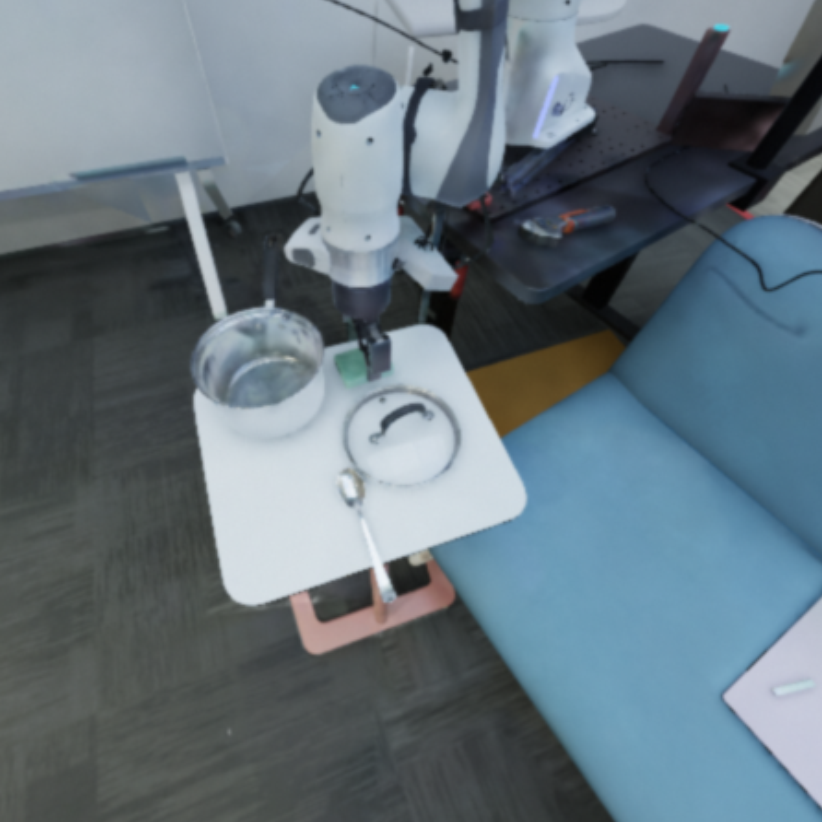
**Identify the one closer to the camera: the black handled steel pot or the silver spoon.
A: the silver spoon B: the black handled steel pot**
A

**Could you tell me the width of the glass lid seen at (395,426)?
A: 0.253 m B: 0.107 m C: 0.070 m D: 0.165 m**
D

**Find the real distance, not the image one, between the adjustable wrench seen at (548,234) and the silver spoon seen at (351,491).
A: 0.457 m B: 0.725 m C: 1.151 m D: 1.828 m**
A

